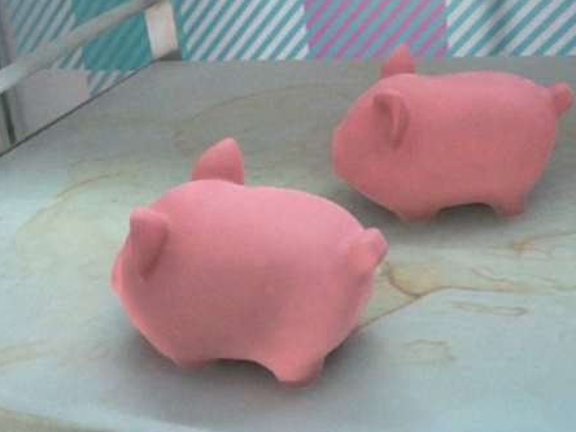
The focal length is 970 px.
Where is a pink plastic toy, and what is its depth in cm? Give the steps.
Position in the image: (453, 147)
Edge pixels: (343, 118), (544, 165)
Size in pixels = √((544 - 343)² + (165 - 118)²) = 206 px
Real size ≈ 4.1 cm
Distance = focal length · real size / size in pixels = 970 · 4.1 / 206 = 19.3 cm
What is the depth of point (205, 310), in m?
0.149
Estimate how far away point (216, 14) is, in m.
0.634
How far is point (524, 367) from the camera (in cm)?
14.7
